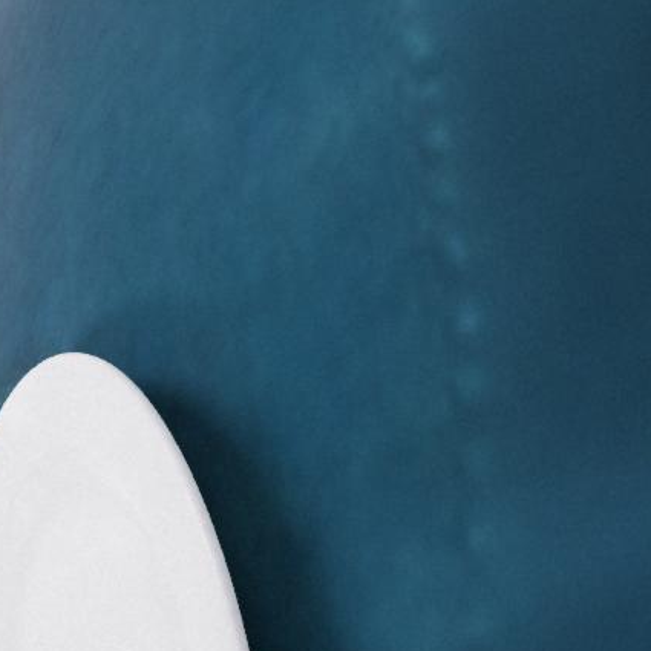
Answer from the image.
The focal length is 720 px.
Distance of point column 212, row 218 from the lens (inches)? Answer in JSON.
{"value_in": 6.7}
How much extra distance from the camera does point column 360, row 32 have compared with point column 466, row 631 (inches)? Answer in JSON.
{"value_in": 1.6}
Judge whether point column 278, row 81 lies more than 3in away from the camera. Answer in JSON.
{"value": true}
